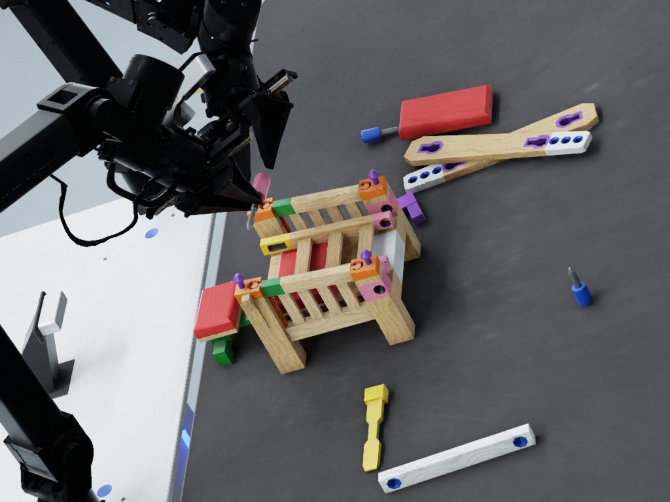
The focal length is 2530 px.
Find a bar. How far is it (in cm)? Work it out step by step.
Pixel: (481, 451)
Opposite edges: (380, 483), (533, 433)
Span in pixels = √((533 - 380)² + (483 - 433)²) = 161 px
Physical span ≈ 17.4 cm
Distance = focal length · physical span / span in pixels = 2530 · 17.4 / 161 = 273.4 cm
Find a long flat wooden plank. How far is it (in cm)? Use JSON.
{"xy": [517, 146], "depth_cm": 303.9}
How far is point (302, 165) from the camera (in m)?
3.237
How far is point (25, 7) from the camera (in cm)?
309.8
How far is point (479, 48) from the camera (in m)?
3.268
